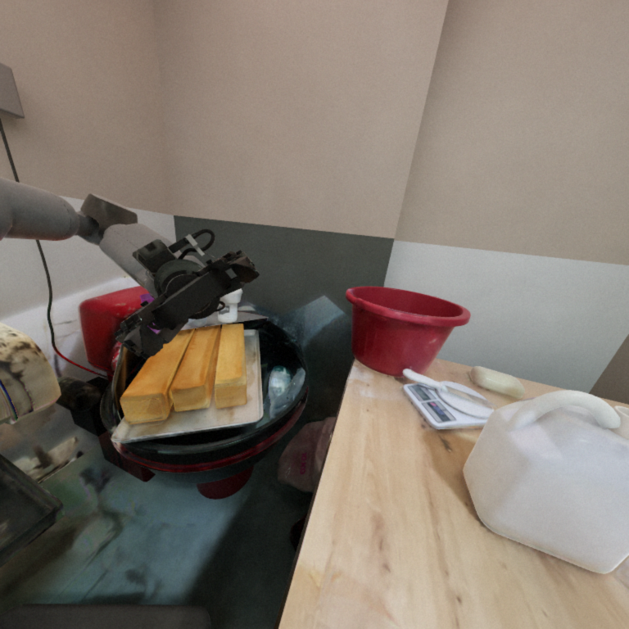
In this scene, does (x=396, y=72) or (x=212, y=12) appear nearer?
(x=396, y=72)

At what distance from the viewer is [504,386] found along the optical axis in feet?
2.265

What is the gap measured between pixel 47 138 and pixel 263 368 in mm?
1410

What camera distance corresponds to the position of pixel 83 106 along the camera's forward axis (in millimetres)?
923

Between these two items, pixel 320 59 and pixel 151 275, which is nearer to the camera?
pixel 151 275

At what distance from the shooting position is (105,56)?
3.124 feet

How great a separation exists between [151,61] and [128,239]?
4.955 feet

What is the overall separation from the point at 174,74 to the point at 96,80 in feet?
1.282

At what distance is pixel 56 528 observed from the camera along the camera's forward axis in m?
0.899

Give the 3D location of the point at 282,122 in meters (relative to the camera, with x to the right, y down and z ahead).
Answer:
(-0.158, -0.965, 1.034)

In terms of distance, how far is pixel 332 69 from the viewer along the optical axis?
91.4cm

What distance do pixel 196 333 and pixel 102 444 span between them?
2.939 feet

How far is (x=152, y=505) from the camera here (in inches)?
39.73

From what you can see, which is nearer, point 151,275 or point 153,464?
point 151,275

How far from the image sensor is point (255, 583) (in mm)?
820

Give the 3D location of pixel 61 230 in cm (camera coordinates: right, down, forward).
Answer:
(-45.7, -15.2, 37.2)

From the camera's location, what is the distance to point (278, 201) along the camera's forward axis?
1149mm
